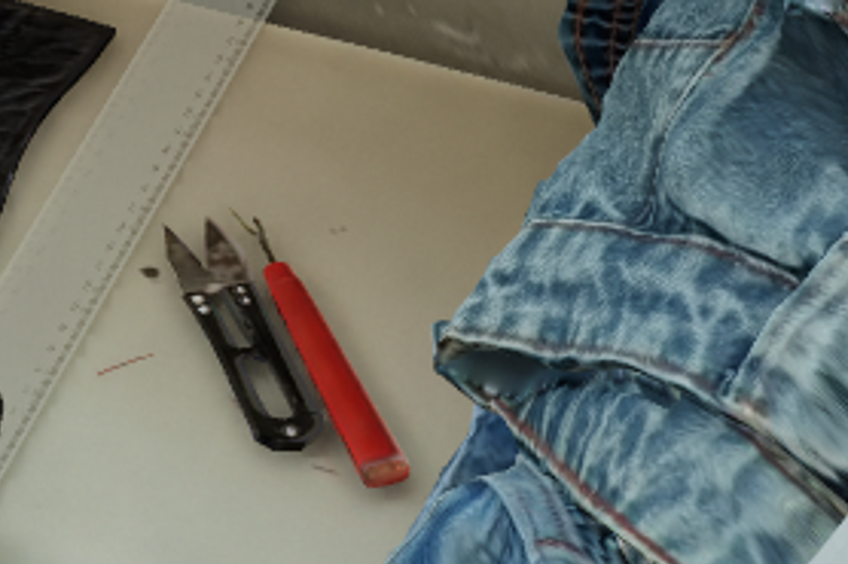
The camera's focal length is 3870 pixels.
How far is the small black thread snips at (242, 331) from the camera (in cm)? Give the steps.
True span ≈ 2.2 cm
Edge pixels: (210, 347), (271, 317)
Span in the image = √((271 − 210)² + (347 − 317)²) = 68 px
Depth = focal length × true span / span in the image = 3870 × 2.2 / 68 = 125.2 cm
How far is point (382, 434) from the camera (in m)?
1.158
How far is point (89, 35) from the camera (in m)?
1.290
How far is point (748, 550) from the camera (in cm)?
92.6
